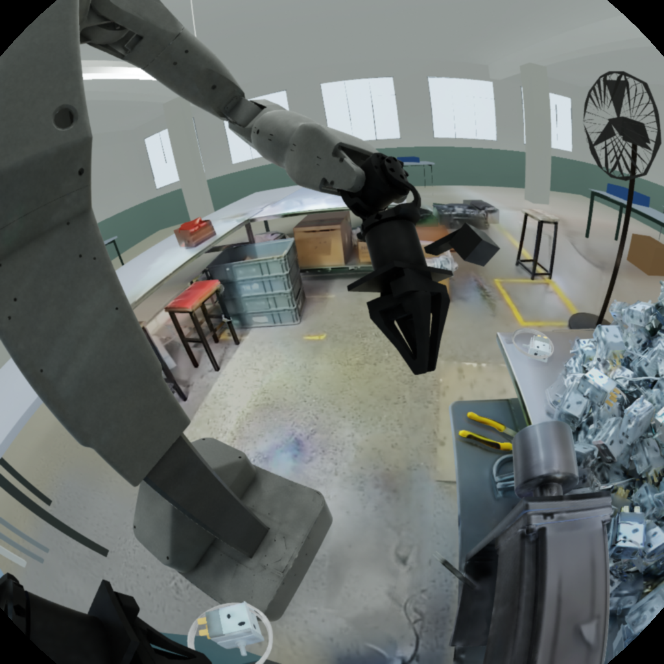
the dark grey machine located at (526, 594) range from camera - 4.5 inches
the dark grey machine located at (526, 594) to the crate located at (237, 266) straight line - 83.5 inches
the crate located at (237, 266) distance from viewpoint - 77.7 inches
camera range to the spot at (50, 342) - 9.5 inches
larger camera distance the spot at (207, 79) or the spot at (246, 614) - the spot at (207, 79)
